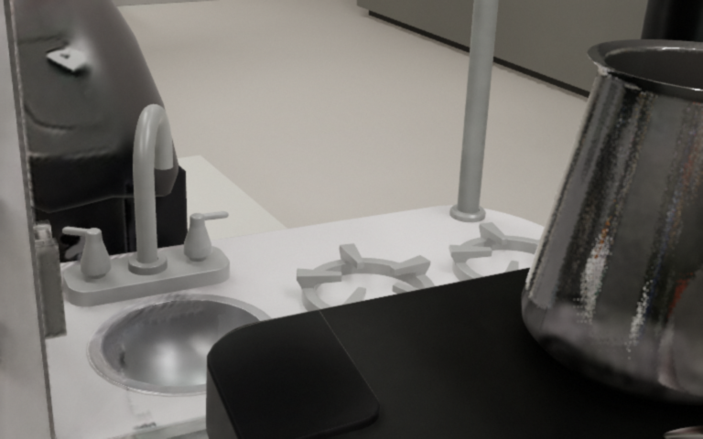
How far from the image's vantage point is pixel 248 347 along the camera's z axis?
0.674 ft

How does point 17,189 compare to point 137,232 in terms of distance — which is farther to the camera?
point 137,232

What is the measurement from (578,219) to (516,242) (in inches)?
31.75

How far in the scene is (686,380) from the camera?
0.622 feet

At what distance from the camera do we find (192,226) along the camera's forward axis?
34.84 inches

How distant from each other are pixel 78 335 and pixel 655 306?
682 millimetres

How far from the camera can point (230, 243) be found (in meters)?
0.981

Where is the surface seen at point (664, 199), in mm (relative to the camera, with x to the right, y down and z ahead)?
(63, -4, 184)

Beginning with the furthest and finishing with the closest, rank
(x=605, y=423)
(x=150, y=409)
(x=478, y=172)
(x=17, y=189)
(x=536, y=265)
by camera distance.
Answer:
(x=478, y=172)
(x=150, y=409)
(x=17, y=189)
(x=536, y=265)
(x=605, y=423)

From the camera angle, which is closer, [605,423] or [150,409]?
[605,423]

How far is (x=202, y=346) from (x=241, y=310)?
54mm

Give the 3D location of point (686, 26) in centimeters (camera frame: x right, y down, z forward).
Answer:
(9.9, -5.7, 26.9)

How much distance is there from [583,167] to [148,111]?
70.7 centimetres

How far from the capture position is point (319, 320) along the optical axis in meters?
0.217

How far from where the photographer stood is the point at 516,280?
0.817ft

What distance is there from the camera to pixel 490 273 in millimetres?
942

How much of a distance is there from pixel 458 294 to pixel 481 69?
0.783m

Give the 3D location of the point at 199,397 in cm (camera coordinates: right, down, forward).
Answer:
(-11.9, 14.0, 71.8)

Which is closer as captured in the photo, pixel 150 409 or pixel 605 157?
pixel 605 157

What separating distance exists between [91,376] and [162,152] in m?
0.267

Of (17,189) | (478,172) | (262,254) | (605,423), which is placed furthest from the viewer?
(478,172)

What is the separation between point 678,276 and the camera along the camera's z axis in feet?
0.608

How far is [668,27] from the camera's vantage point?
10.69 inches
